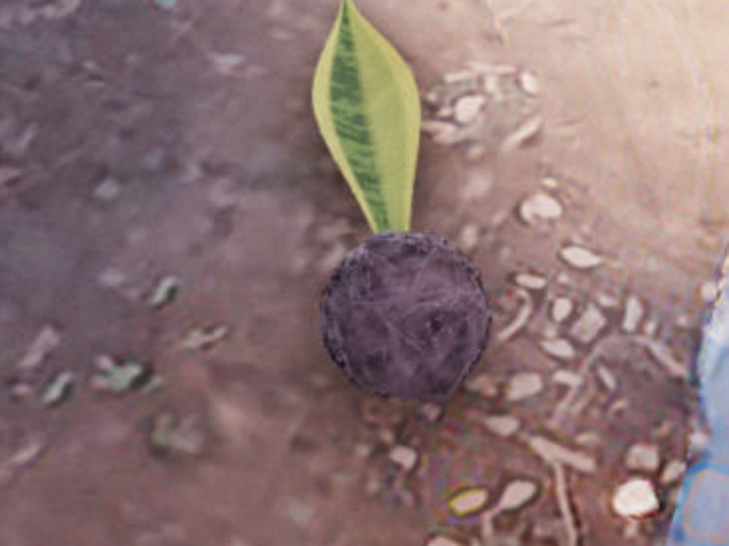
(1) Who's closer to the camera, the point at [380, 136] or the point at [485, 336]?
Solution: The point at [485, 336]
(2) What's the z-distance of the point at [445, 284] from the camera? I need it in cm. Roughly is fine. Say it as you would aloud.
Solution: Thirty-five centimetres
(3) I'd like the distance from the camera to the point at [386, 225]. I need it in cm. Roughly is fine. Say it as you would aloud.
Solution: Thirty-nine centimetres
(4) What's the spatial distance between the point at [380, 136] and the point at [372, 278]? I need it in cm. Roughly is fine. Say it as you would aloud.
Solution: Nine centimetres
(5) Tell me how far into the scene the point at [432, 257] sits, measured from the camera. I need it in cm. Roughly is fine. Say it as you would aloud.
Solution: Thirty-five centimetres
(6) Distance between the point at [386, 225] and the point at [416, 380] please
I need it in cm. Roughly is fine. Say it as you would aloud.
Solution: Six centimetres
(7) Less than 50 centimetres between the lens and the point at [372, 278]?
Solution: Yes
